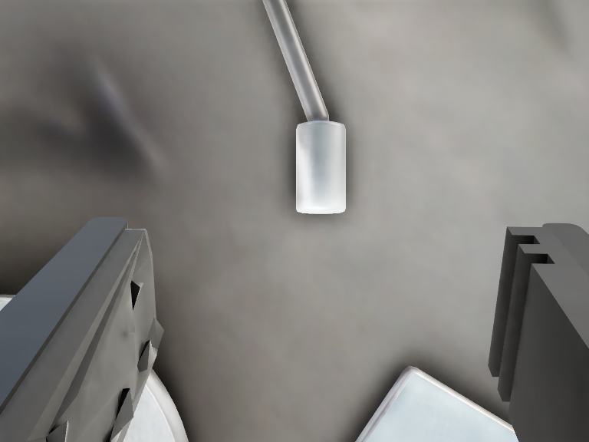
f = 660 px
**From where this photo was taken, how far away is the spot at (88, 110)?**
15.0cm

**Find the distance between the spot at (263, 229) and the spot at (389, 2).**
5.9cm

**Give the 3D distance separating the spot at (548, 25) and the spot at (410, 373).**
8.3cm

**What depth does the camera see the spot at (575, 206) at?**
14.7cm

